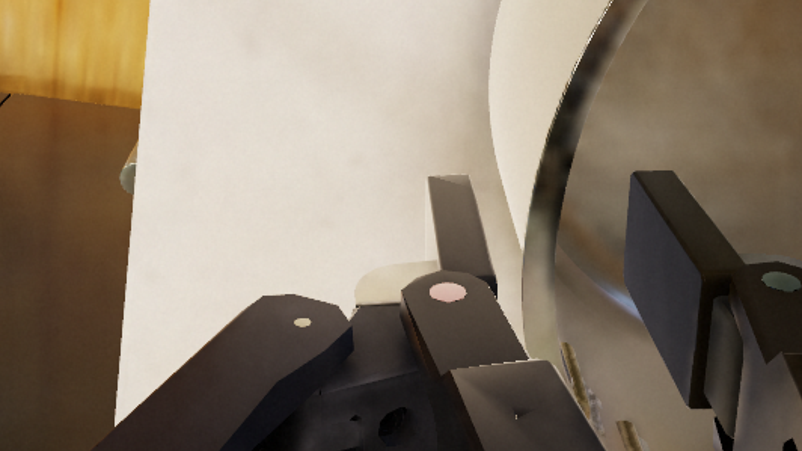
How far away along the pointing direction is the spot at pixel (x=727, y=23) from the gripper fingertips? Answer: Roughly 7.8 cm
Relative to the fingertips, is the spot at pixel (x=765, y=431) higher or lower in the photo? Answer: Lower
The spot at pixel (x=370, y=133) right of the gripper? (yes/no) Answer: No
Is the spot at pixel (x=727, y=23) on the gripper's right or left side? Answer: Right
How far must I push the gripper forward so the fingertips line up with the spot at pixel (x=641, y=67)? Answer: Roughly 7.9 cm
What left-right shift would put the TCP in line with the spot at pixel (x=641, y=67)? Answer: 3.7 cm to the right
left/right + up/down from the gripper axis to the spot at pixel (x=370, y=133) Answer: 2.9 cm to the left, 1.5 cm down
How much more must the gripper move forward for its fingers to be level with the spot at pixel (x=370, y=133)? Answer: Roughly 8.4 cm
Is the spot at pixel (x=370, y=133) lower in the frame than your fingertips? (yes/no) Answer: No
